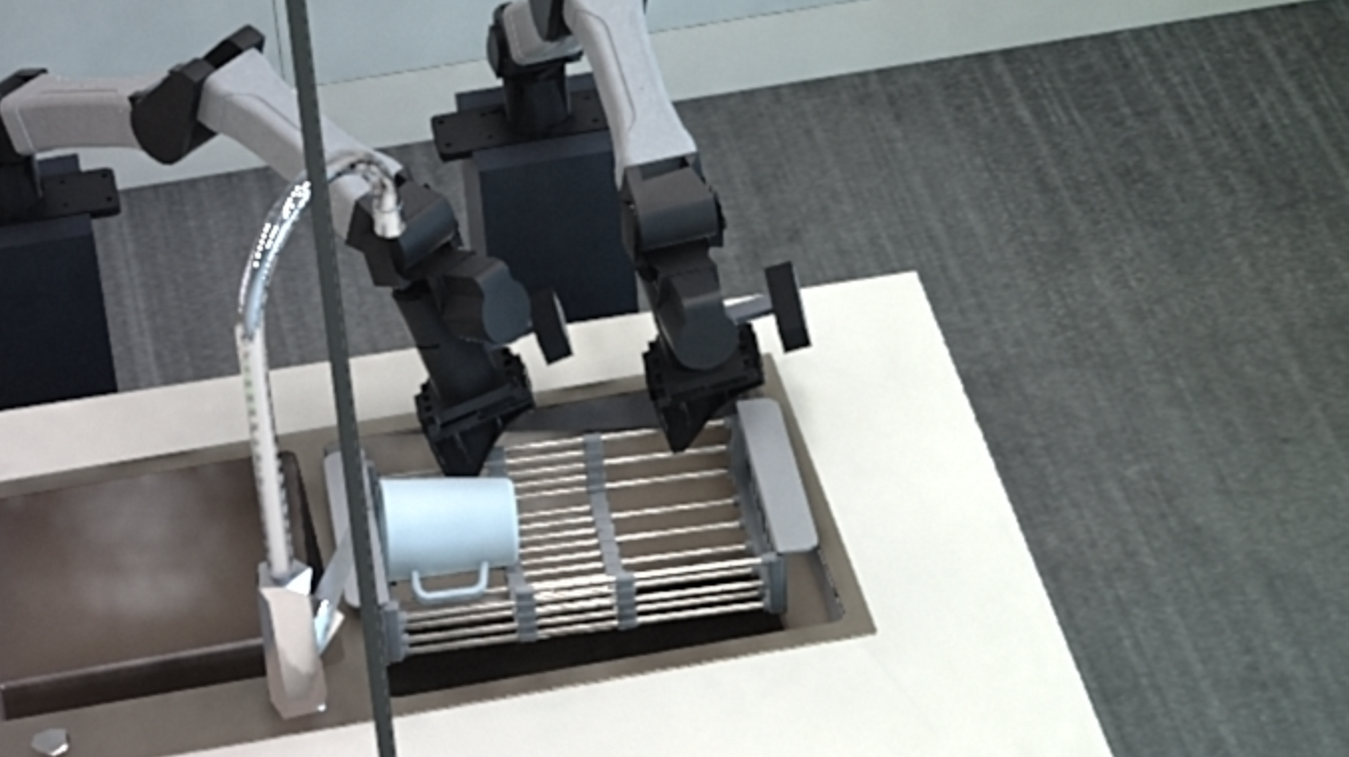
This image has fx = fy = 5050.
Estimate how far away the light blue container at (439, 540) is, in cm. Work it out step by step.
True size ~ 10.6 cm
Opposite edges: (448, 478), (448, 601)
Size in the image = 601 - 478 = 123 px
Depth = focal length * true size / size in the image = 5050 * 10.6 / 123 = 435.2 cm
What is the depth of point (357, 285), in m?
6.02
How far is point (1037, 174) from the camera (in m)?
6.11
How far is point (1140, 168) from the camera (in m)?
6.10
